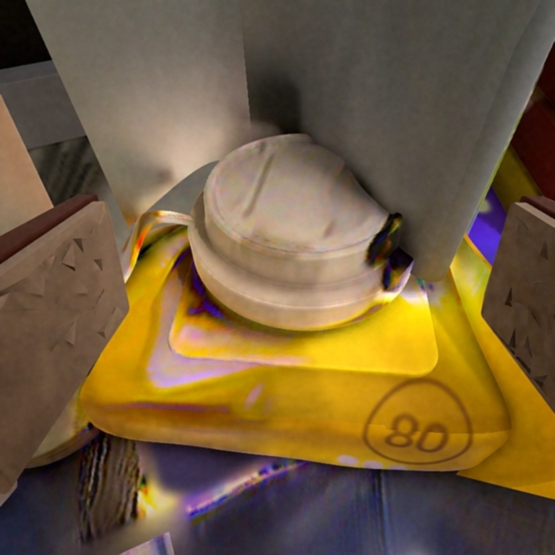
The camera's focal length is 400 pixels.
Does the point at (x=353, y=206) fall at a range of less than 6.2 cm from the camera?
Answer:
No.
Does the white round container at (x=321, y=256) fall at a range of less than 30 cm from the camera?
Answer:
Yes.
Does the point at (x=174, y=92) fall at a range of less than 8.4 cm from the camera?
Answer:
No.
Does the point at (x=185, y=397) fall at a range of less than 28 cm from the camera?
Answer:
Yes.
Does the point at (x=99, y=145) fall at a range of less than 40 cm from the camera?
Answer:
Yes.
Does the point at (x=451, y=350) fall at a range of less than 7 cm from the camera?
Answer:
No.
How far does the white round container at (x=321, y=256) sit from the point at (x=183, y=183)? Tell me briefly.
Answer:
Estimated: 18.6 cm.
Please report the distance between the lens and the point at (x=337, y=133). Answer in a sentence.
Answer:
That's 15.8 cm.
